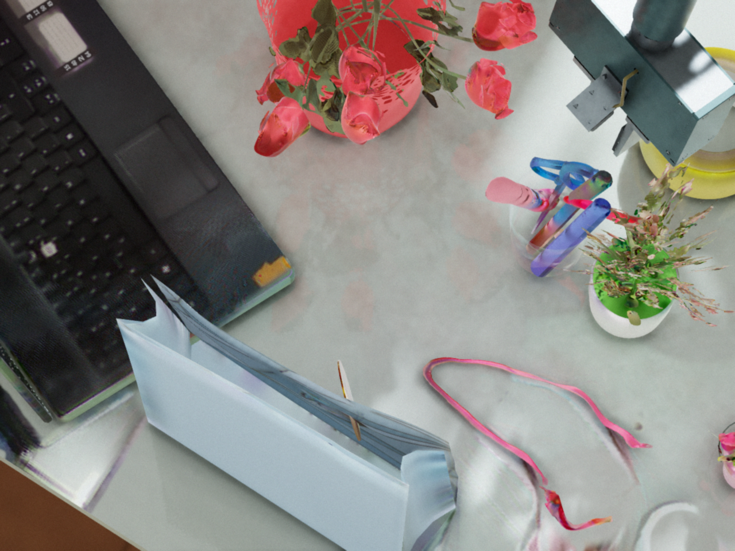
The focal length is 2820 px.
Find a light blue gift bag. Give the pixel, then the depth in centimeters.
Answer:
[310, 456], 213.5 centimeters

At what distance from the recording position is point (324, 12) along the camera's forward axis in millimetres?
2357

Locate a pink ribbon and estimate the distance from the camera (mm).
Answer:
[629,437], 2367 mm

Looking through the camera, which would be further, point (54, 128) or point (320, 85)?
point (54, 128)

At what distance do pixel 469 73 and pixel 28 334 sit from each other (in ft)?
1.477

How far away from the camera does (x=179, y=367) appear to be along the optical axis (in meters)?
2.111

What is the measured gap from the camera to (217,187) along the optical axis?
243.3 cm

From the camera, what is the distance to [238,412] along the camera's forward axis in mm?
2142

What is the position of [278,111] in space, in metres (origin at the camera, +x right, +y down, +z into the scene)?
(-0.070, -0.129, 2.202)

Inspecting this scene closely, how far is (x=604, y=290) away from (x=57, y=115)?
1.656 feet

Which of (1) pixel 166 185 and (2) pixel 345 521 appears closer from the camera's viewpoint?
(2) pixel 345 521

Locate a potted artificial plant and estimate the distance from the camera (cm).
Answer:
(639, 283), 235.7 cm

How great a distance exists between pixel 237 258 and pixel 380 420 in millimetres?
360

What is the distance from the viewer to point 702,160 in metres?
2.398

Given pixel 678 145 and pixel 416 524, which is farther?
pixel 416 524

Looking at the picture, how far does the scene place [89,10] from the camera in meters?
2.485

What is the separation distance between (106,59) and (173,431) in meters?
0.347

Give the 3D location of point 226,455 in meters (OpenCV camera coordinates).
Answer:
(-0.116, 0.147, 2.308)

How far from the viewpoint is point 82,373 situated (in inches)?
93.59

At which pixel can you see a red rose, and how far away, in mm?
(276, 135), 2207 mm

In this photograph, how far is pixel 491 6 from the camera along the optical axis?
7.358ft
